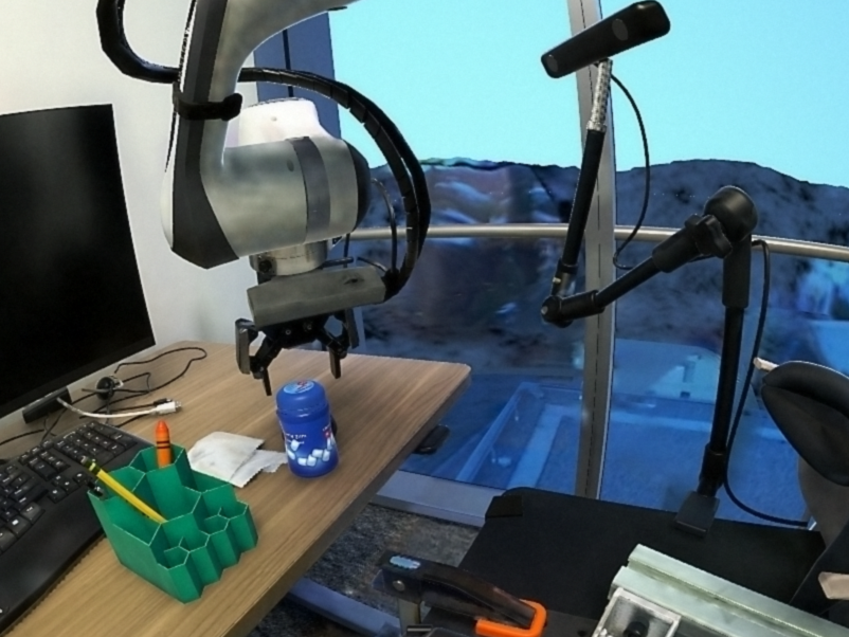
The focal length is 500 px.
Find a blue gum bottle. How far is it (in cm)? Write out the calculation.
Position in the image: (309, 431)
Endpoints: (285, 445), (333, 436)
Size in pixels = sqrt((333 - 285)^2 + (445 - 436)^2) = 49 px
Real size: about 5.3 cm
Distance = focal length * real size / size in pixels = 500 * 5.3 / 49 = 54.1 cm
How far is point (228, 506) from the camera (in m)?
0.441
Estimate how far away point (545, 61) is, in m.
0.397
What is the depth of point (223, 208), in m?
0.346
